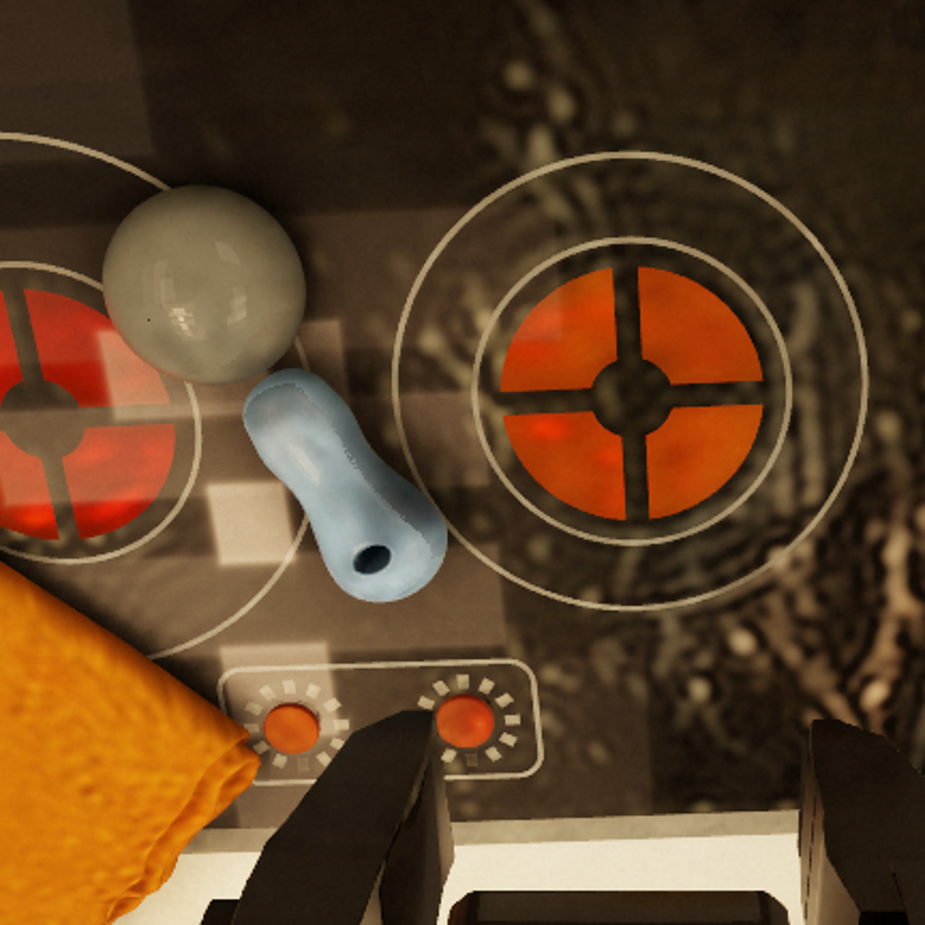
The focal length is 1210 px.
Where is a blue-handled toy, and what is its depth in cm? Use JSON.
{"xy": [189, 270], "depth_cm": 20.3}
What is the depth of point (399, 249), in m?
0.218
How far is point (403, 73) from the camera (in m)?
0.208
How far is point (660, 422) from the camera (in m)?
0.229
